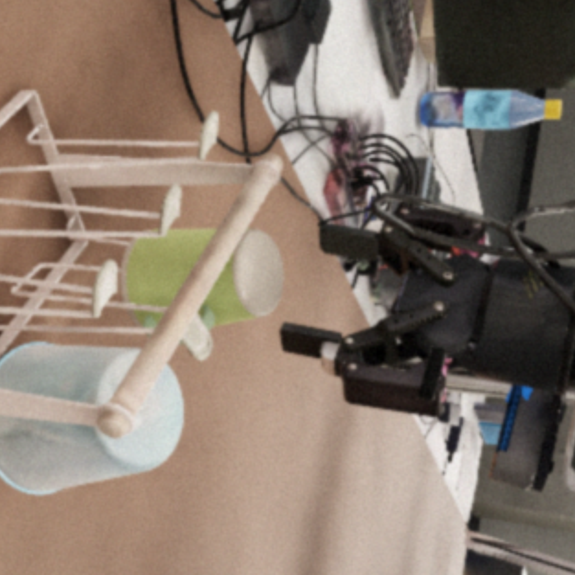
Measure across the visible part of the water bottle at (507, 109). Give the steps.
Actual span ≈ 23.3 cm
Opposite edges: (420, 109), (559, 109)
Span in pixels = 559 − 420 = 139 px
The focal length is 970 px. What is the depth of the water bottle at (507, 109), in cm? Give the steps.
Distance from the camera = focal length × actual span ÷ span in pixels = 970 × 23.3 ÷ 139 = 162.6 cm
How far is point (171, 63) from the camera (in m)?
0.86
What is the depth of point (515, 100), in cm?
167.1
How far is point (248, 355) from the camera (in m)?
1.08
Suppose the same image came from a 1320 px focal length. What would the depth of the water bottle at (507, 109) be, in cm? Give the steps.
Distance from the camera = focal length × actual span ÷ span in pixels = 1320 × 23.3 ÷ 139 = 221.3 cm
